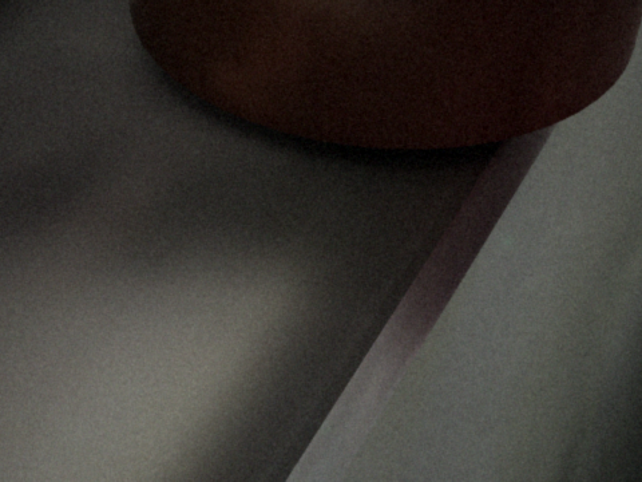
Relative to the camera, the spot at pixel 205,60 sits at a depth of 437 millimetres.
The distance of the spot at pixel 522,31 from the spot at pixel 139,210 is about 77 millimetres.
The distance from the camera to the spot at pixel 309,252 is 414 millimetres.
